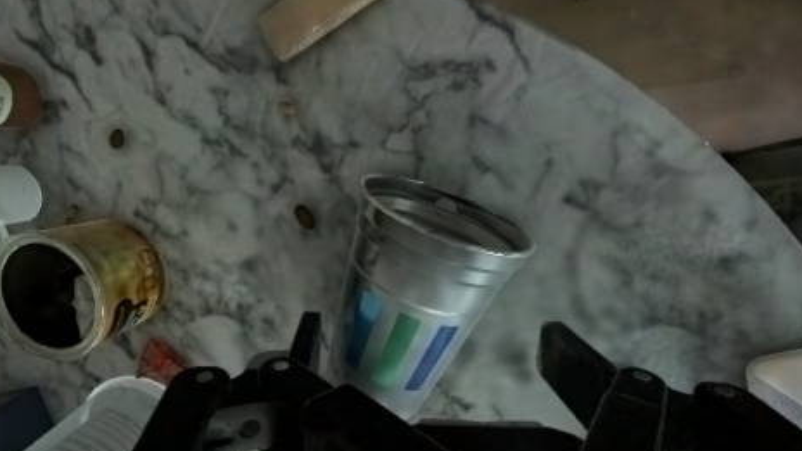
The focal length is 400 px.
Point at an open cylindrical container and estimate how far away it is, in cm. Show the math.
Location: (114, 284)
Opposite edges: (67, 226), (88, 352)
Size in the image = √((88 − 67)² + (352 − 226)²) = 128 px
Real size ≈ 8.1 cm
Distance from the camera = focal length × real size ÷ size in the image = 400 × 8.1 ÷ 128 = 25.3 cm
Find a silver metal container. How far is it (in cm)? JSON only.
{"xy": [403, 322], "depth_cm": 19.1}
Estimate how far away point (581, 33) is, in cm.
86.6
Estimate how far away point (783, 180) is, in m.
0.843
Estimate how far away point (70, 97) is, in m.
0.291
